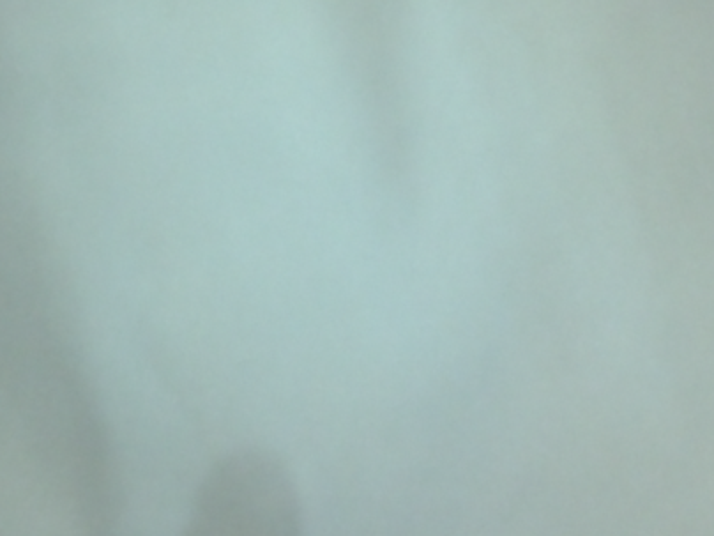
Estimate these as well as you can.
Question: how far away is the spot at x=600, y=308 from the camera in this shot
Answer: Roughly 7.4in

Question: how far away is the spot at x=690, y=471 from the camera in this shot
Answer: Roughly 8.2in

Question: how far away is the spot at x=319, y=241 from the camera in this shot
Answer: Roughly 6.2in

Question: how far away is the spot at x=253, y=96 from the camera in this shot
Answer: Roughly 5.9in

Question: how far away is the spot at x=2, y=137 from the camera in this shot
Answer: Roughly 5.3in

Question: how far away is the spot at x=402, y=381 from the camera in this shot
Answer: Roughly 6.7in

